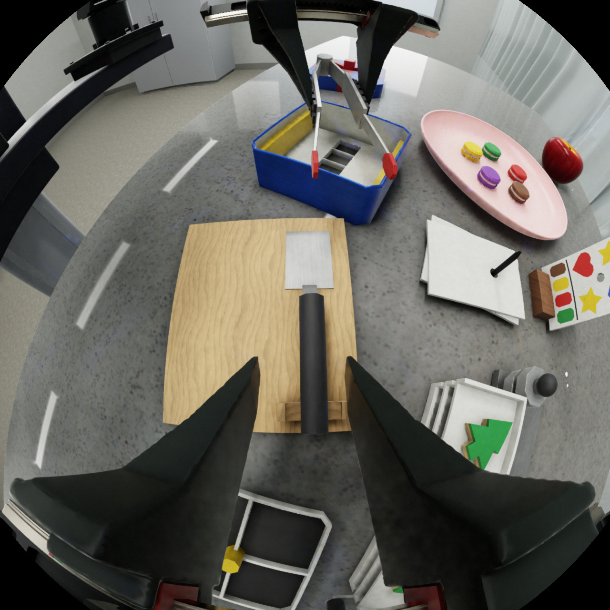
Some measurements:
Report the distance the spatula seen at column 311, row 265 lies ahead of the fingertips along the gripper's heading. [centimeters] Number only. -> 10.4
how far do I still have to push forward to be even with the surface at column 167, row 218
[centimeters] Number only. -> 15.5
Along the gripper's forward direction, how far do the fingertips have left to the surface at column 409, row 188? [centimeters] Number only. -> 18.5
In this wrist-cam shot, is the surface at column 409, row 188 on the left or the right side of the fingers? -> right
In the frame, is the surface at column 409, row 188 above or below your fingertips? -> Above.
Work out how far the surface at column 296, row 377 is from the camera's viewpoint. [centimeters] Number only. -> 15.8
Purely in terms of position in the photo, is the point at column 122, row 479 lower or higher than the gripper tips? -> Lower.
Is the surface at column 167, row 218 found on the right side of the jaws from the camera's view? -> No.
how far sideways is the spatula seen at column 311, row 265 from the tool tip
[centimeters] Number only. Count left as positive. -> -0.6
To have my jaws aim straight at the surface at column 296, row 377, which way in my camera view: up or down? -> down
